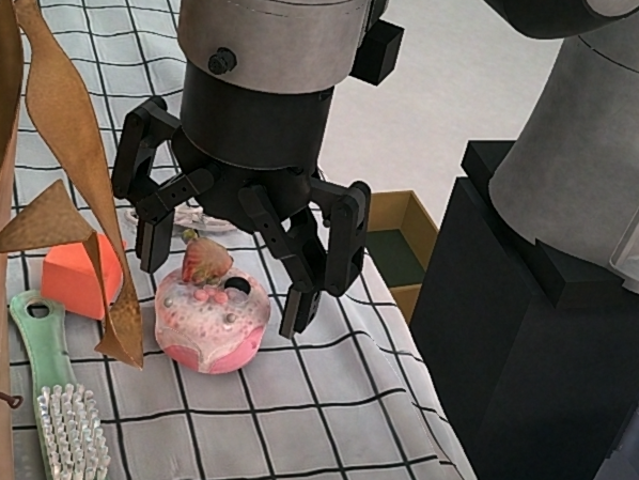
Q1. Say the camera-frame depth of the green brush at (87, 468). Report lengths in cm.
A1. 54.5 cm

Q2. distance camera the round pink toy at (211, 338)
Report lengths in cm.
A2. 62.3 cm

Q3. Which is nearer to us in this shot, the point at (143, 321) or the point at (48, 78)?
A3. the point at (48, 78)

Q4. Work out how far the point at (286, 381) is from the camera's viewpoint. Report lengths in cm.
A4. 65.2 cm

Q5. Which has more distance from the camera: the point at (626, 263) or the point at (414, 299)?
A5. the point at (414, 299)

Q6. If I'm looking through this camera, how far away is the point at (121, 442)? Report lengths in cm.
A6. 59.3 cm

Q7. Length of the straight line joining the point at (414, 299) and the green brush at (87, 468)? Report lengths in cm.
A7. 83.8 cm

